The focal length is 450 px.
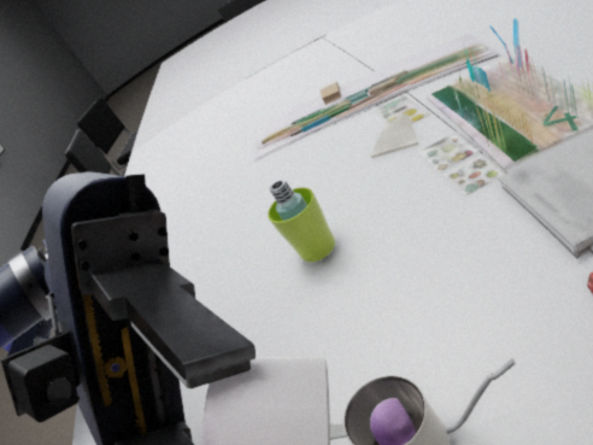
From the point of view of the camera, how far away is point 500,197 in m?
0.570

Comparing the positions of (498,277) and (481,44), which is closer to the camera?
(498,277)

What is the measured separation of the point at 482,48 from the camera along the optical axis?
906mm

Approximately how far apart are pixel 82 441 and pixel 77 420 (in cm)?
5.6

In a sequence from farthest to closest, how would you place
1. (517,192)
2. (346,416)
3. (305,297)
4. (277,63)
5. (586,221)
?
1. (277,63)
2. (305,297)
3. (517,192)
4. (586,221)
5. (346,416)

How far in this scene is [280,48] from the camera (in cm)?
168.6

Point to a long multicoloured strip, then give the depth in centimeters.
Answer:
[363,93], 98.7 centimeters

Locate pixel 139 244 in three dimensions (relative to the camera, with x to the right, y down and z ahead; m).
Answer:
(-0.061, 0.007, 0.167)

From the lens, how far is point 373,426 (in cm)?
33.4

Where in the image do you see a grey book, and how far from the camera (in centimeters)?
(571, 199), 48.4 centimeters

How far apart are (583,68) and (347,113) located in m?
0.507

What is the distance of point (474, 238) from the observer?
1.772 feet

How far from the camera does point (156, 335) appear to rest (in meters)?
0.109

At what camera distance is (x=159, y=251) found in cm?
17.2

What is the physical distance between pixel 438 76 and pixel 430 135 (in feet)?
0.775

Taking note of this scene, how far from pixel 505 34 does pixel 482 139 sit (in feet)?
1.550

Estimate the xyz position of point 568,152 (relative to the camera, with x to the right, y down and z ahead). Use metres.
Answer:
(0.380, -0.112, 0.548)

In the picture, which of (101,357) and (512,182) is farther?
(512,182)

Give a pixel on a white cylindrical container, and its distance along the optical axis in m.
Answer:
(427, 440), 0.319 m

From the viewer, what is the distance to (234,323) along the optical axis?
2.082ft
